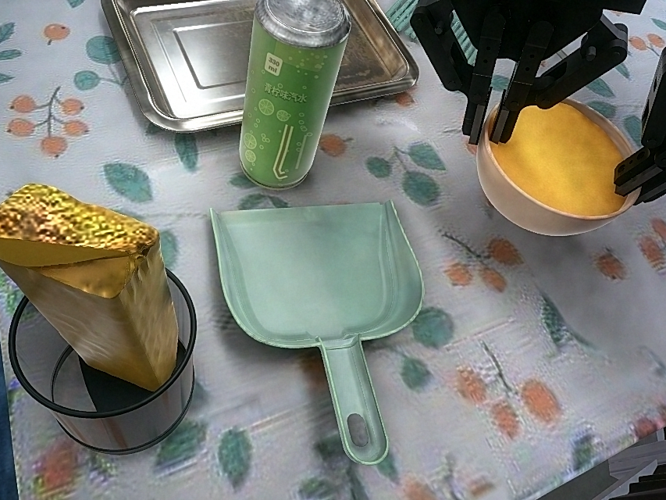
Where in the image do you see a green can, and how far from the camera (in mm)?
(304,88), 346 mm

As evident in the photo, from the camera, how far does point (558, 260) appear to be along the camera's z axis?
1.503 ft

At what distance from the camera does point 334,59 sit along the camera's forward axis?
0.339 metres

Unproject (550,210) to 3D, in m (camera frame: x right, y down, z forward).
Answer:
(0.142, -0.026, 0.369)

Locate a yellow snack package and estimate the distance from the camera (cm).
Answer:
[82, 257], 19.2 cm

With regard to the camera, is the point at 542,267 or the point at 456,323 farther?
the point at 542,267

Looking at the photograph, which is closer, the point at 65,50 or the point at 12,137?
the point at 12,137

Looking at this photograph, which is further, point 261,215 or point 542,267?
point 542,267

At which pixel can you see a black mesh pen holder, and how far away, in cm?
(132, 423), 26.8 cm

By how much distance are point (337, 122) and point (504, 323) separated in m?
0.217

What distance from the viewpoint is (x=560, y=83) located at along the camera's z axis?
0.347 m

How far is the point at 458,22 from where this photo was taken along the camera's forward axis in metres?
0.585

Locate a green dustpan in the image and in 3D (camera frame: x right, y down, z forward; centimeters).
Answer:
[340, 305], at (0.5, 3.9, 39.2)

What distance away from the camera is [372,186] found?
1.500 ft

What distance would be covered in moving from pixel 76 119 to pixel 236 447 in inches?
10.95

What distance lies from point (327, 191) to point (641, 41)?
0.453 m

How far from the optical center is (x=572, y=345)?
1.376 feet

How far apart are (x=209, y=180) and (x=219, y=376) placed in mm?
155

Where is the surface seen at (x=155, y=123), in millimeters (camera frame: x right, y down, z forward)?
(-135, -96, 424)

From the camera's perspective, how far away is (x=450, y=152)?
0.496m

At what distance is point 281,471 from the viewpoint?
1.089ft
